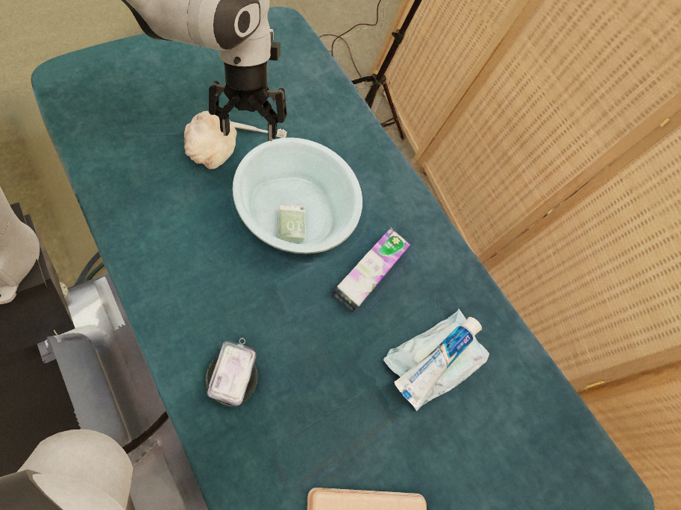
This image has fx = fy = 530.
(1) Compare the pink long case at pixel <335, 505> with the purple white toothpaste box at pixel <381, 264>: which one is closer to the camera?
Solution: pink long case
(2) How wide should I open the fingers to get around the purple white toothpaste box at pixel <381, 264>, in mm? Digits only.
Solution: 55
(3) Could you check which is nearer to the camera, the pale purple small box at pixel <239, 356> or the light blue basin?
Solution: pale purple small box
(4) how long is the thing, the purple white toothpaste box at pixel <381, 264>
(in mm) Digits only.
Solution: 189
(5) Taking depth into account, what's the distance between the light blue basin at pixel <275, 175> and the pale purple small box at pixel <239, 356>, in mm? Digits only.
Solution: 400
